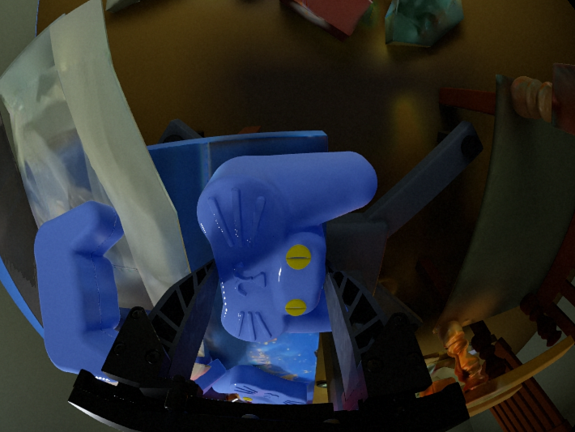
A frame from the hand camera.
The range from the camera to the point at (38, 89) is 104 mm.
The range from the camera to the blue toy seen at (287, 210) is 105 mm.
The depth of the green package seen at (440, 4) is 371 mm.
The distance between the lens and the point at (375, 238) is 564 mm.
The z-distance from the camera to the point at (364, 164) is 108 mm.
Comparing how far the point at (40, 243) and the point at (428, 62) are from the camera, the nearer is the point at (40, 243).
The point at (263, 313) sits 137 mm from the camera.
